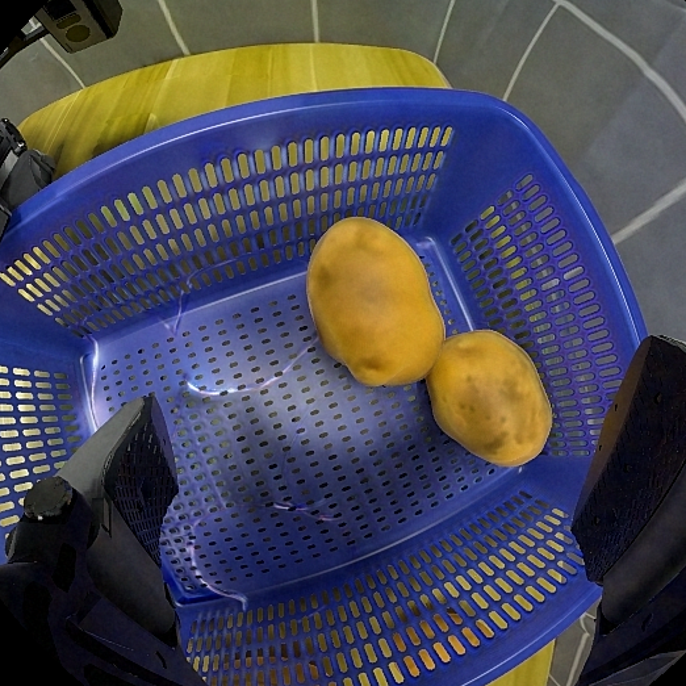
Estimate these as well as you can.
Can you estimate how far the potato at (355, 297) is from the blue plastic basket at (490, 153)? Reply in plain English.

The direct distance between the blue plastic basket at (490, 153) and the potato at (355, 297) works out to 0.118 meters.

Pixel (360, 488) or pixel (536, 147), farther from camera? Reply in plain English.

Of the pair pixel (360, 488) and pixel (536, 147), the one farther out is pixel (360, 488).

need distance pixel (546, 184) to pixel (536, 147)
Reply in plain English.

The 3D distance between pixel (546, 184) and pixel (536, 147) comes to 0.020 meters.

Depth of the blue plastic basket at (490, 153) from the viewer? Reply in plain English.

The range from the camera to the blue plastic basket at (490, 153) is 0.141 meters.

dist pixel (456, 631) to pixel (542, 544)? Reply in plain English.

The estimated distance from pixel (542, 544) to pixel (456, 631) is 0.068 meters.

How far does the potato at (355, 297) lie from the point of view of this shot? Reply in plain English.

The distance from the camera to the potato at (355, 297) is 0.130 meters.

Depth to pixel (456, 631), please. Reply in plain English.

From the viewpoint of this photo, pixel (456, 631) is 0.096 meters away.

